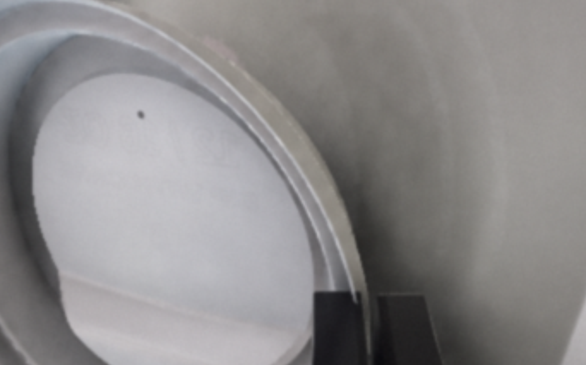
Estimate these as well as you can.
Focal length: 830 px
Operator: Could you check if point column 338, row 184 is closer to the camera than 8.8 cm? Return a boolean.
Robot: false
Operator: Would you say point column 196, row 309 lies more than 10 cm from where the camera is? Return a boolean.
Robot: true
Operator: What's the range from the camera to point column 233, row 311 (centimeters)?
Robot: 14.3 cm
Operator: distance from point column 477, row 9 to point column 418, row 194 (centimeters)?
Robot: 2.7 cm
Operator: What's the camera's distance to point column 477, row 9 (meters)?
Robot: 0.105 m
